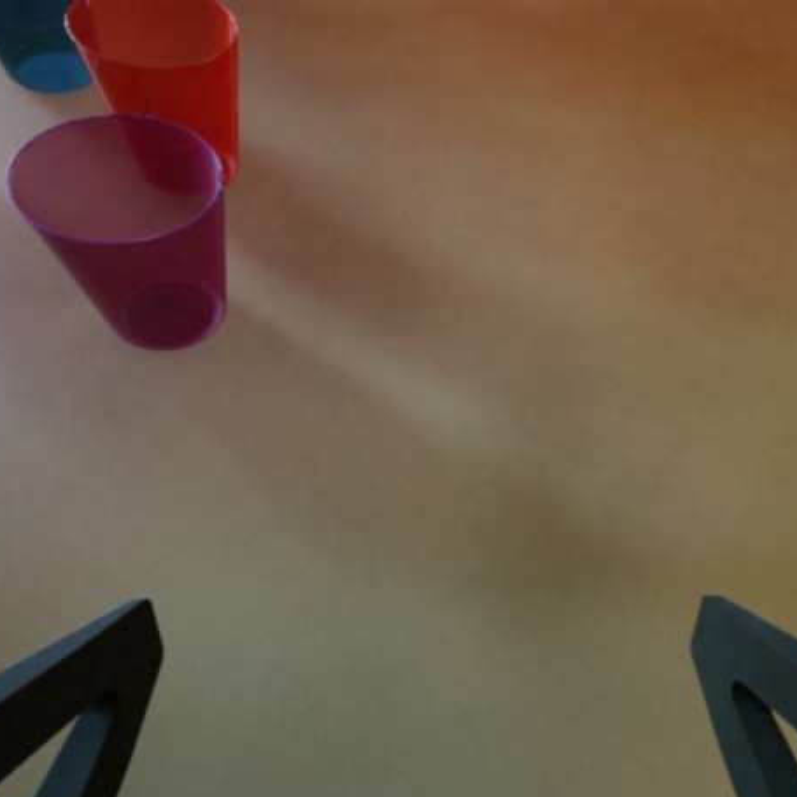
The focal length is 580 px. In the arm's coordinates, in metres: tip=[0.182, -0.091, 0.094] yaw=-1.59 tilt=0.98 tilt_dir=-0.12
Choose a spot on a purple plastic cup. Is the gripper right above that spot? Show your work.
Purple plastic cup: pixel (104, 186)
Going straight down, the gripper lands at: (380, 695)
Error right in the image ≈ -0.139 m
Error up in the image ≈ 0.206 m
Image right, in the arm's axes = (cos(yaw), sin(yaw)) = (cos(-1.59), sin(-1.59)) = (-0.019, -1.000)
Image up, in the arm's axes = (-sin(yaw), cos(yaw)) = (1.000, -0.019)
Move = error right * image right + error up * image up = -0.139 * (-0.019, -1.000) + 0.206 * (1.000, -0.019) = (0.209, 0.135) m
Target = tip + move = (0.182, -0.091) + (0.209, 0.135) = (0.391, 0.044) m
Distance to move = sqrt(0.209^2 + 0.135^2) = 0.249 m
Lined up (within 0.02 m)? 0.249 >= 0.02, so no
